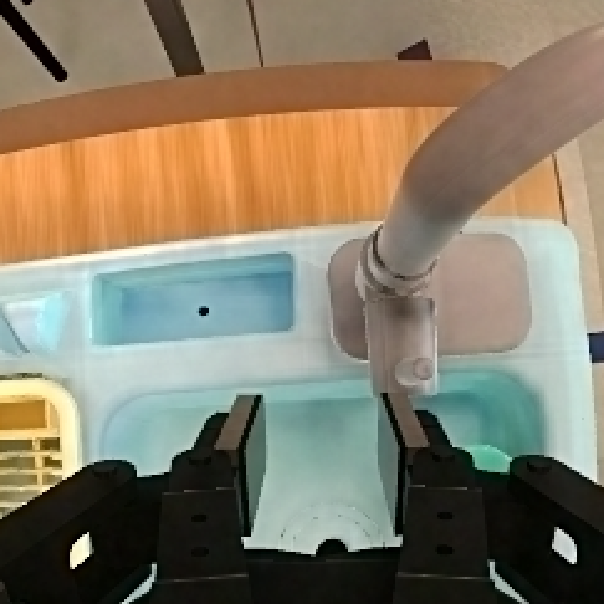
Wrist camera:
What's the distance to the gray toy faucet knob seen at (403, 371) from the camera position? Tell me briefly. It's 19.0 centimeters away.
How far is it from the yellow dish rack seen at (13, 416) over to the gray toy faucet knob seen at (403, 371)? Tell me briefly. Just about 21.8 centimeters.
I want to know how far the spot at pixel (316, 289) is from the camera. Tell me briefly. It's about 26.2 centimeters away.
Let me check the distance from the gray toy faucet spout seen at (453, 175) to the spot at pixel (446, 473). Tell me briefly. I'd say 5.9 centimeters.
How far is the spot at pixel (403, 408) from the spot at pixel (316, 289)? Tell me briefly. About 12.7 centimeters.
